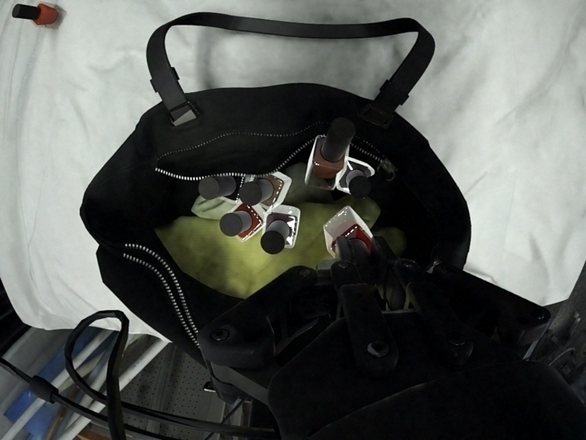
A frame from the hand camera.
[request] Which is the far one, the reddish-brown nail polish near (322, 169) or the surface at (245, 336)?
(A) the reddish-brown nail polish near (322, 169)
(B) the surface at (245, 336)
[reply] A
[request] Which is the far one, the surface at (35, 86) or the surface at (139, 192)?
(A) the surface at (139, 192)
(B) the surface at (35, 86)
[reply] B
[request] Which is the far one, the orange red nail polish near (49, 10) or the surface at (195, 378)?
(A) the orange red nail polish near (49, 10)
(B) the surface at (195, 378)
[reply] B
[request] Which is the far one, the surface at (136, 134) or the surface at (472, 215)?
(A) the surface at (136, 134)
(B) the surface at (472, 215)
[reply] B
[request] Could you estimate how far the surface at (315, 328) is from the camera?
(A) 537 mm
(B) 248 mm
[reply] B
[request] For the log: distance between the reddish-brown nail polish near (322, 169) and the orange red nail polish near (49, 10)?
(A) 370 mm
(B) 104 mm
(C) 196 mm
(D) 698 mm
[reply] A
